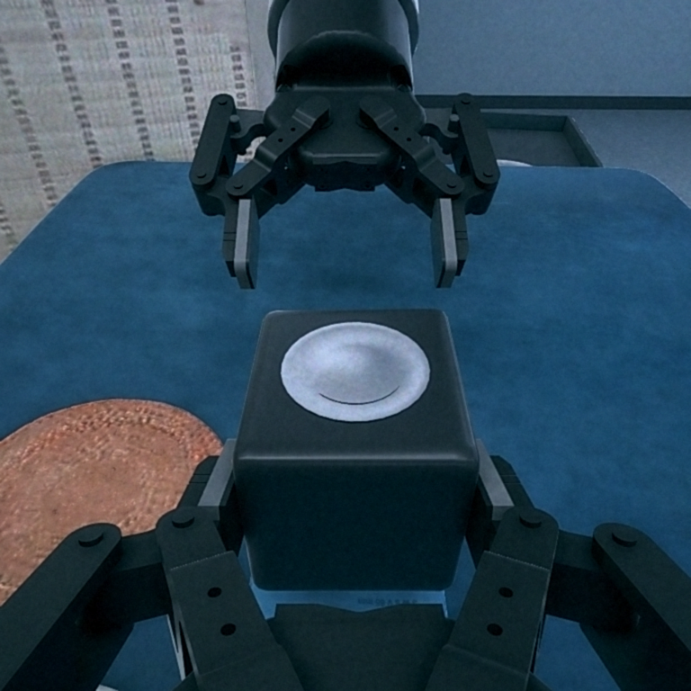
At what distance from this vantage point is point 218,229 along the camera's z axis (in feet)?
1.856

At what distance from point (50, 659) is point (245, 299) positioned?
38.6cm

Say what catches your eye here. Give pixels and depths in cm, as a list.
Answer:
- small speaker (341, 498): 13.6 cm

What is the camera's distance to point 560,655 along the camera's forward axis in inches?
9.70

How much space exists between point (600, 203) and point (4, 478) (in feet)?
2.057

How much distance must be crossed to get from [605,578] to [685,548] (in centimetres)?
22.3

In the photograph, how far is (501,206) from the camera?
2.021ft

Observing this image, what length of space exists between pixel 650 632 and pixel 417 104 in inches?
9.94

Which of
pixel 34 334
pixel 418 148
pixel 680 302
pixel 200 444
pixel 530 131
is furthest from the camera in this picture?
pixel 530 131

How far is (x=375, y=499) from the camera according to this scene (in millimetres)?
136

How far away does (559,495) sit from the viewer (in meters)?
0.314

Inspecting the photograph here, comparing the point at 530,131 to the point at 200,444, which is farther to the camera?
the point at 530,131

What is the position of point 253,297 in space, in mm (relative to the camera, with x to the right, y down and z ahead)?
(-80, -42, 469)

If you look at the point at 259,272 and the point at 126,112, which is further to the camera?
the point at 126,112

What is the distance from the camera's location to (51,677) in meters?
0.094

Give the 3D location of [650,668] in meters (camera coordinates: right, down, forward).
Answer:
(0.056, 0.059, 0.099)

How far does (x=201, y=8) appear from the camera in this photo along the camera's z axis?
64.2cm

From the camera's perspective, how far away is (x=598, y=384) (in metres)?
0.387
